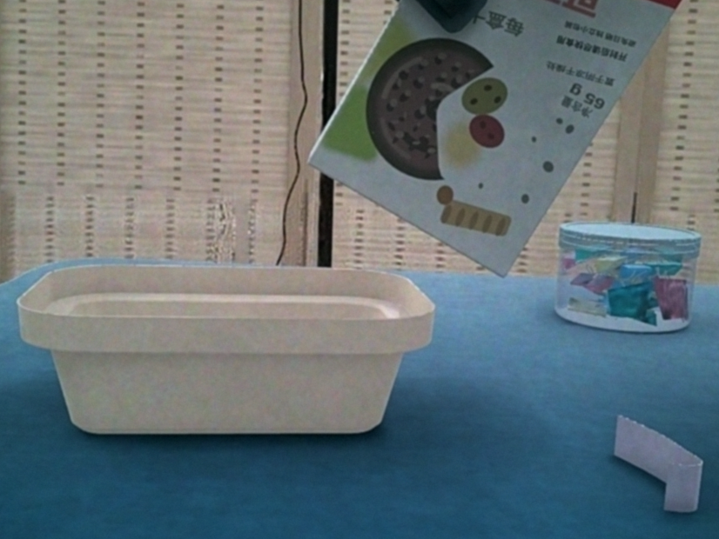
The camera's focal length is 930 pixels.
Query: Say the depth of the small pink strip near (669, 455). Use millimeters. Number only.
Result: 383
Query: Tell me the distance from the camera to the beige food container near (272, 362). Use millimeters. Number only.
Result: 407
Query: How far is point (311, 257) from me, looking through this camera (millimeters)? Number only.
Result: 1381
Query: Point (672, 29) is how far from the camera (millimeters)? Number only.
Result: 1317
